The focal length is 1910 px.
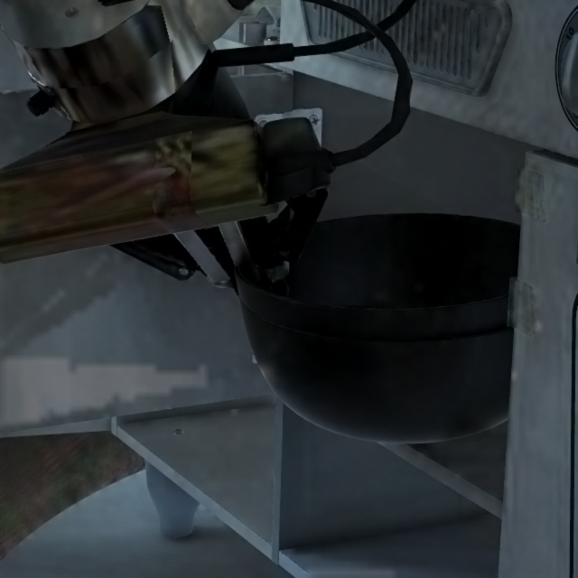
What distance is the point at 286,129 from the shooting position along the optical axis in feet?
2.66

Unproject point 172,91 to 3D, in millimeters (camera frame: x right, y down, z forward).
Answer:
(-52, -88, 852)

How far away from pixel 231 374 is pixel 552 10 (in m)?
0.34

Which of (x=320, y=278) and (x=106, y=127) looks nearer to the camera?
(x=106, y=127)

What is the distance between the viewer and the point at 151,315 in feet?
3.41

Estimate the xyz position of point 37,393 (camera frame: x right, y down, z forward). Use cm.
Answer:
(-13.4, 5.6, 102.0)

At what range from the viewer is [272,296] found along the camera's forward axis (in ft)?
2.98

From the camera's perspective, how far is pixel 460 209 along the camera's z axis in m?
1.13

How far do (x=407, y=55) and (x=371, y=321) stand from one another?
0.13 meters

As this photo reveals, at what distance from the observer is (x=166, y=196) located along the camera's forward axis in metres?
0.81

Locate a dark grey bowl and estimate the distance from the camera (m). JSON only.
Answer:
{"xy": [322, 393], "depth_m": 0.913}

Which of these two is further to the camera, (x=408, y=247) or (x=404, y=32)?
(x=408, y=247)

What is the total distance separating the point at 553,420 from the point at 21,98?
0.33 metres

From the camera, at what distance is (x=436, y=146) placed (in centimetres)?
110.8

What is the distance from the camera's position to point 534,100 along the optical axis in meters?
0.84

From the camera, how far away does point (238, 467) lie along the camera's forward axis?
1262 millimetres

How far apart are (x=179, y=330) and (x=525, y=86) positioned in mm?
287

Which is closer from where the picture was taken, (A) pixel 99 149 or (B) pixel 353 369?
(A) pixel 99 149
